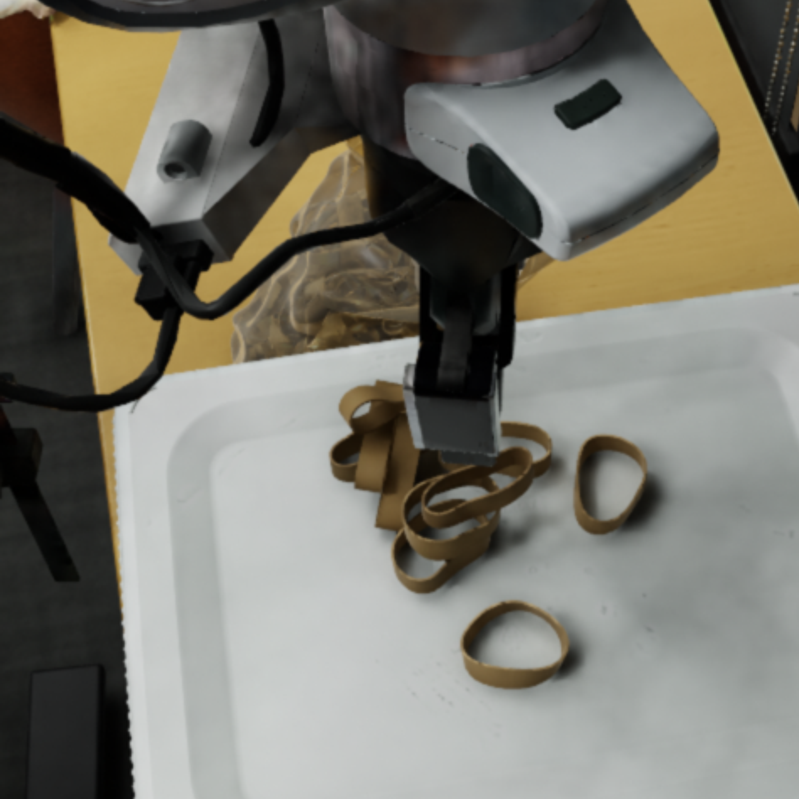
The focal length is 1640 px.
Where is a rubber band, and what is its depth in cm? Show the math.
Position in the image: (600, 440)
Edges: (574, 481), (643, 489)
Span in the image = √((643 - 574)² + (489 - 481)²) = 69 px
Actual span ≈ 3.2 cm
Depth = focal length × actual span / span in the image = 1640 × 3.2 / 69 = 76.1 cm
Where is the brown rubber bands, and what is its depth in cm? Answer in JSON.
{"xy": [434, 553], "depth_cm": 72.2}
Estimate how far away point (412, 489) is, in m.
0.733
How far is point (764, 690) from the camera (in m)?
0.706
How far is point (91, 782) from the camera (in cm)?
155.7
